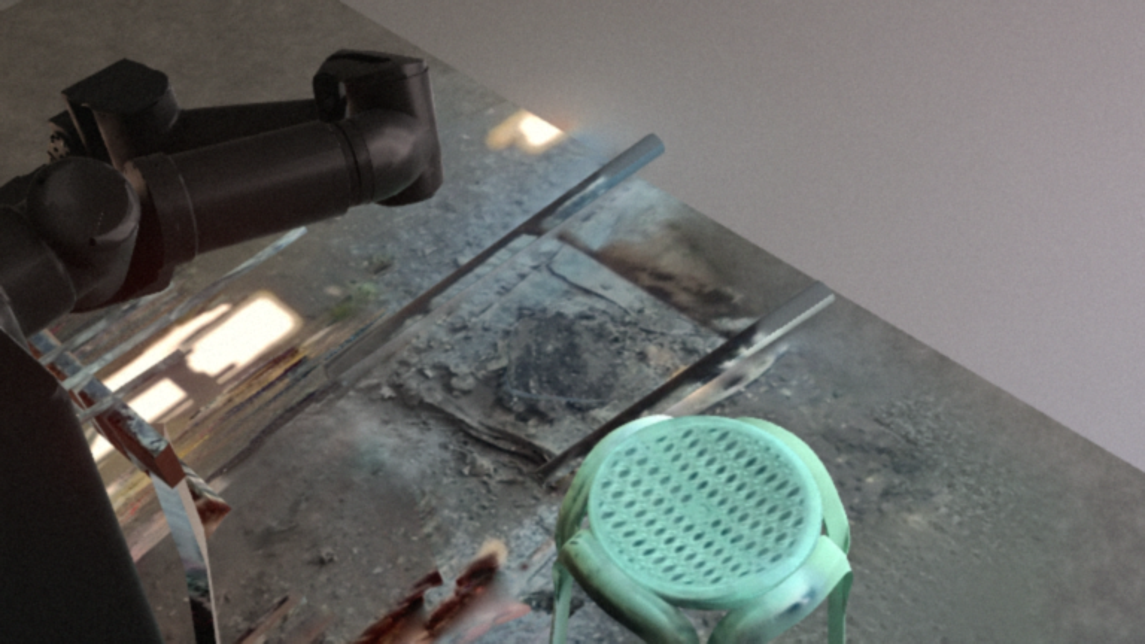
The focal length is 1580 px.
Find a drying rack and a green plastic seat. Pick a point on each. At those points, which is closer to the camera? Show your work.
Drying rack: at (128, 434), depth ≈ 161.5 cm
Green plastic seat: at (643, 501), depth ≈ 185.0 cm
Depths: 161.5 < 185.0
Closer: drying rack
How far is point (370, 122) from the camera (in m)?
1.352
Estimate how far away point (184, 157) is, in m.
1.282
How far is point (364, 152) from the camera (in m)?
1.337
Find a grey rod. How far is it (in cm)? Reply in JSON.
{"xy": [172, 313], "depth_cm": 171.9}
